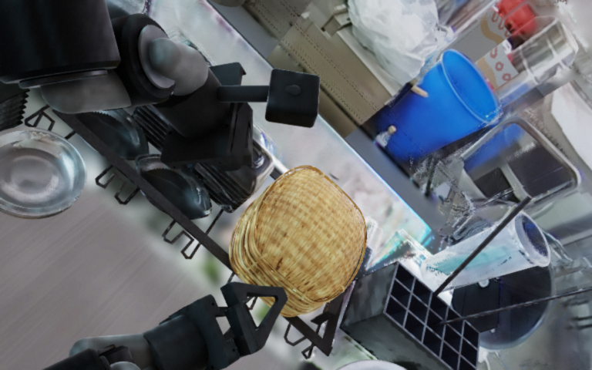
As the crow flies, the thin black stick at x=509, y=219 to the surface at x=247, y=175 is 33.5 centimetres.
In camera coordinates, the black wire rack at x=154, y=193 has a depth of 51.4 centimetres.
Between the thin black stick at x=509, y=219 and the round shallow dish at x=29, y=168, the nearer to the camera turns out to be the round shallow dish.
